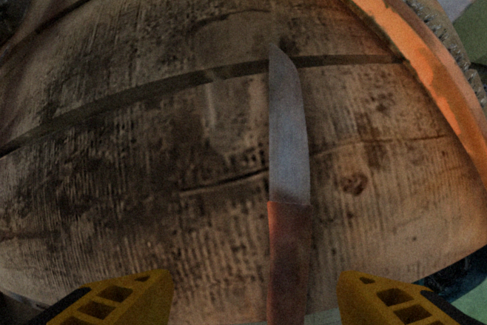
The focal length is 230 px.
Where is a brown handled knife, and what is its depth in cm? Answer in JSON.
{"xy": [291, 272], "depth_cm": 10.0}
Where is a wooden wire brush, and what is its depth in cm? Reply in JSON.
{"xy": [438, 78], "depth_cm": 9.7}
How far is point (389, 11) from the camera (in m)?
0.10
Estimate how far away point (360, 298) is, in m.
0.07
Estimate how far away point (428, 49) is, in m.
0.09
